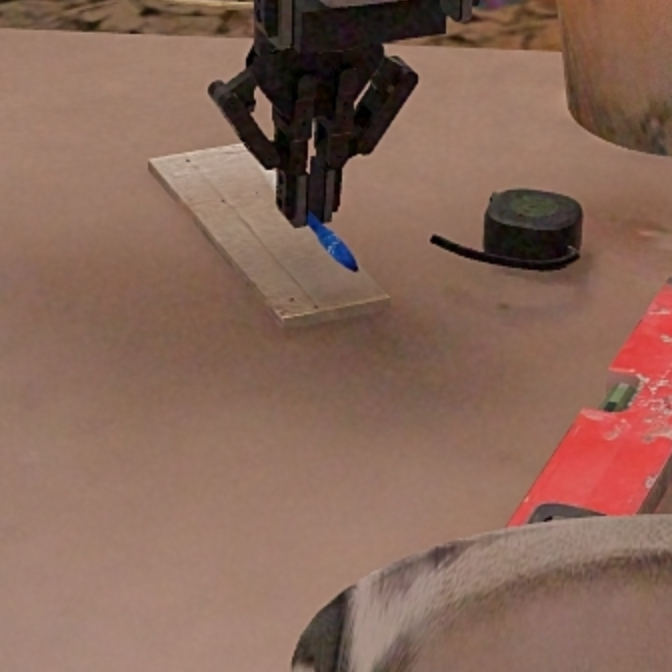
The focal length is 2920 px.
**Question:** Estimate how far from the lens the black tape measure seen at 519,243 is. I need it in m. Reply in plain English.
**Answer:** Approximately 1.83 metres.

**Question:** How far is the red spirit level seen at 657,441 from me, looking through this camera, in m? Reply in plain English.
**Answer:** Somewhere near 1.62 metres.

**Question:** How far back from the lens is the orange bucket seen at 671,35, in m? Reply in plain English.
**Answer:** Looks like 1.93 metres.

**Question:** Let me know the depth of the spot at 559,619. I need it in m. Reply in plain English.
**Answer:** Estimated at 1.26 metres.

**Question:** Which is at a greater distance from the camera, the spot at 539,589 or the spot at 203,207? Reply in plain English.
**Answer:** The spot at 203,207 is deeper.

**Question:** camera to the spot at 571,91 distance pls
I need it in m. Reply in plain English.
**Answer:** Depth: 2.03 metres.

